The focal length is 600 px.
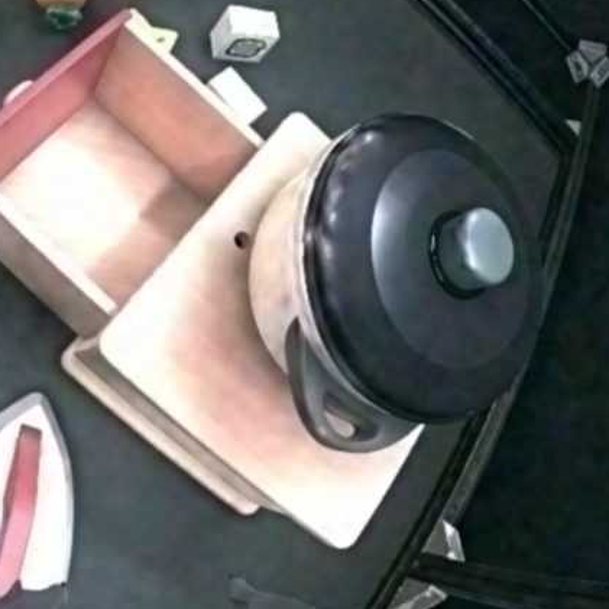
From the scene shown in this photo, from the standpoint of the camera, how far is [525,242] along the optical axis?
236mm

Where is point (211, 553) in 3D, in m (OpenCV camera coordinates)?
(-0.048, 0.151, 0.338)

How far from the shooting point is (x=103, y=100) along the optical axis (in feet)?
1.040

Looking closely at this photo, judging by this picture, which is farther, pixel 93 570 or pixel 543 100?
pixel 543 100

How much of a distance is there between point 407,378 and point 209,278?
9.3 cm

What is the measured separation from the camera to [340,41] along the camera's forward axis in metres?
0.452

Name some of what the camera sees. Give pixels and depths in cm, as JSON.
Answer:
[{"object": "dark pot lid", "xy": [401, 253], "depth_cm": 20.0}]

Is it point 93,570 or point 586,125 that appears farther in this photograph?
point 586,125

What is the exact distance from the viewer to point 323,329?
7.53 inches

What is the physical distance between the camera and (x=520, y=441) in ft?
1.396

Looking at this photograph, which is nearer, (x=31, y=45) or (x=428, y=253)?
(x=428, y=253)

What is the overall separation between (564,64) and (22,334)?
2.132 feet

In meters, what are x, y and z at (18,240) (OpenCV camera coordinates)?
(-0.120, -0.024, 0.231)

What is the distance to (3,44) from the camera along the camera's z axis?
311 millimetres

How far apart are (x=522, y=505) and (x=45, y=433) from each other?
11.97 inches

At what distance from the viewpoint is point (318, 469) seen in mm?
256

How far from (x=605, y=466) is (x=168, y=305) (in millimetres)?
293

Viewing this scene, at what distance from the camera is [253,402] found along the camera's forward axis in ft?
0.804
